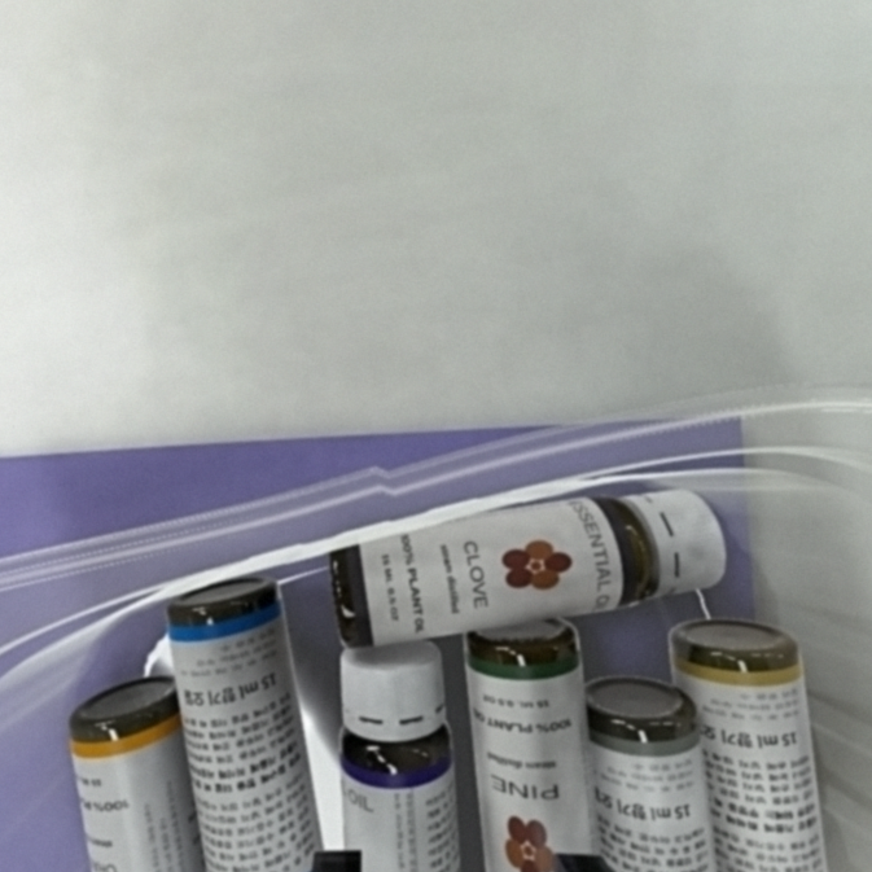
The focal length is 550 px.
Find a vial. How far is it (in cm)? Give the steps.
Location: (253, 824)
Endpoints: (195, 803), (313, 784)
Span in pixels = √((313 - 195)² + (803 - 784)²) = 120 px
Physical span ≈ 2.3 cm
Depth = focal length × physical span / span in pixels = 550 × 2.3 / 120 = 10.5 cm
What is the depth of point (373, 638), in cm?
10.9
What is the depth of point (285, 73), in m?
0.14
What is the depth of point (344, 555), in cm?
11.1
